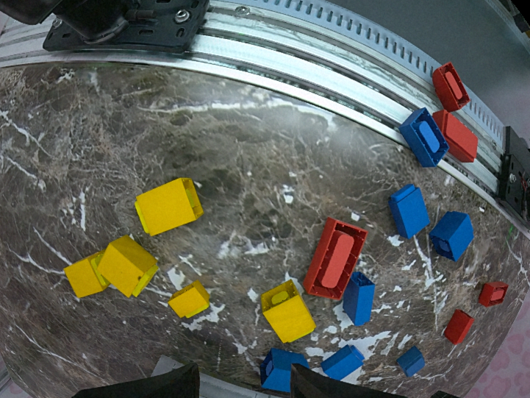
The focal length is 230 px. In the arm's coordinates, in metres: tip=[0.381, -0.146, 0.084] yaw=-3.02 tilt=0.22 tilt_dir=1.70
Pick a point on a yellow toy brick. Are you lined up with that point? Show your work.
Yellow toy brick: at (82, 271)
Going straight down, the gripper lands at: (245, 295)
Gap right in the image ≈ -0.147 m
Gap up in the image ≈ 0.028 m
Image right, in the arm's axes = (cos(yaw), sin(yaw)) = (cos(-3.02), sin(-3.02)) = (-0.993, -0.121)
Image up, in the arm's axes = (-sin(yaw), cos(yaw)) = (0.121, -0.993)
Move = gap right * image right + gap up * image up = -0.147 * (-0.993, -0.121) + 0.028 * (0.121, -0.993) = (0.149, -0.010) m
New position = tip + move = (0.381, -0.146) + (0.149, -0.010) = (0.530, -0.156) m
Distance to move = sqrt(0.149^2 + (-0.010)^2) = 0.149 m
Lined up (within 0.02 m)? 0.149 >= 0.02, so no
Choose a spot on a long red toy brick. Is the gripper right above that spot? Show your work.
Long red toy brick: at (337, 235)
Going straight down, the gripper lands at: (245, 295)
Gap right in the image ≈ 0.074 m
Gap up in the image ≈ 0.061 m
Image right, in the arm's axes = (cos(yaw), sin(yaw)) = (cos(-3.02), sin(-3.02)) = (-0.993, -0.121)
Image up, in the arm's axes = (-sin(yaw), cos(yaw)) = (0.121, -0.993)
Move = gap right * image right + gap up * image up = 0.074 * (-0.993, -0.121) + 0.061 * (0.121, -0.993) = (-0.066, -0.070) m
New position = tip + move = (0.381, -0.146) + (-0.066, -0.070) = (0.315, -0.216) m
Distance to move = sqrt((-0.066)^2 + (-0.070)^2) = 0.096 m
Lined up (within 0.02 m)? 0.096 >= 0.02, so no
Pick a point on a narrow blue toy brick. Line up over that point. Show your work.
Narrow blue toy brick: at (358, 307)
Going straight down, the gripper lands at: (245, 295)
Gap right in the image ≈ 0.097 m
Gap up in the image ≈ 0.000 m
Image right, in the arm's axes = (cos(yaw), sin(yaw)) = (cos(-3.02), sin(-3.02)) = (-0.993, -0.121)
Image up, in the arm's axes = (-sin(yaw), cos(yaw)) = (0.121, -0.993)
Move = gap right * image right + gap up * image up = 0.097 * (-0.993, -0.121) + 0.000 * (0.121, -0.993) = (-0.096, -0.012) m
New position = tip + move = (0.381, -0.146) + (-0.096, -0.012) = (0.285, -0.158) m
Distance to move = sqrt((-0.096)^2 + (-0.012)^2) = 0.097 m
Lined up before the move (within 0.02 m)? 0.097 >= 0.02, so no
